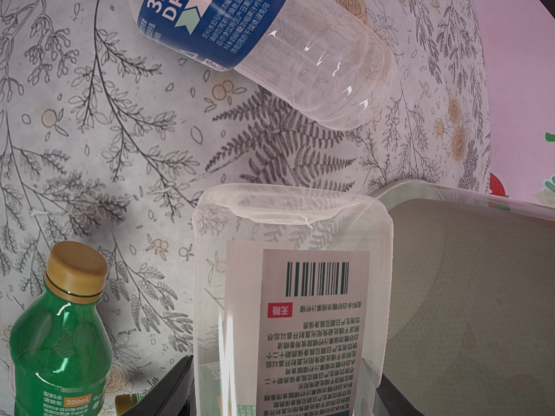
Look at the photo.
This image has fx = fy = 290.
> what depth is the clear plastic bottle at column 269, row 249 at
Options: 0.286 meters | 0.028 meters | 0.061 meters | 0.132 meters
0.061 meters
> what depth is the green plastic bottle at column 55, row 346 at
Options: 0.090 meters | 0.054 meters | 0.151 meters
0.090 meters
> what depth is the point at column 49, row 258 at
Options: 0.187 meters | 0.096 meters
0.096 meters
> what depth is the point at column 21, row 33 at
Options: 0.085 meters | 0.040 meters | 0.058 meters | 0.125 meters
0.085 meters
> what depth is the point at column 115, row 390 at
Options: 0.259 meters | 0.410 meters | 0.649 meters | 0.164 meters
0.164 meters
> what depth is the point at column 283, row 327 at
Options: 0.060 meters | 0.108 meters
0.060 meters
